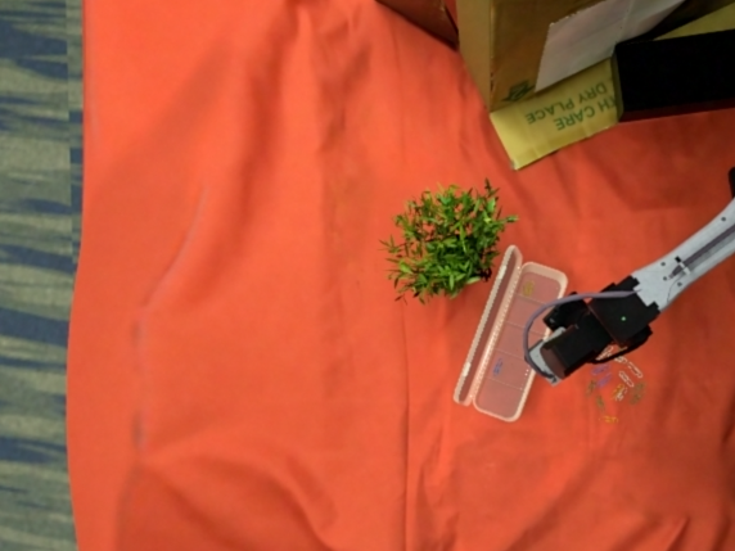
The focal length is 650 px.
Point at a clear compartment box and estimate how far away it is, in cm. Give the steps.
Location: (509, 396)
Edge pixels: (484, 412), (538, 264)
Size in the image = √((538 - 484)² + (412 - 264)²) = 158 px
Physical size ≈ 28.9 cm
Distance = focal length × physical size / size in the image = 650 × 28.9 / 158 = 118.9 cm
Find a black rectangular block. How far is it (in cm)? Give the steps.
Location: (722, 77)
Edge pixels: (697, 33), (708, 111)
Size in the image = √((708 - 697)² + (111 - 33)²) = 79 px
Physical size ≈ 13.9 cm
Distance = focal length × physical size / size in the image = 650 × 13.9 / 79 = 114.4 cm
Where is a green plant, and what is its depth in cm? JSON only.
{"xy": [456, 269], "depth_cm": 105.6}
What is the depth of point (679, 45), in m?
1.177
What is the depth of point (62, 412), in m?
1.937
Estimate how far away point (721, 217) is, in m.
0.785
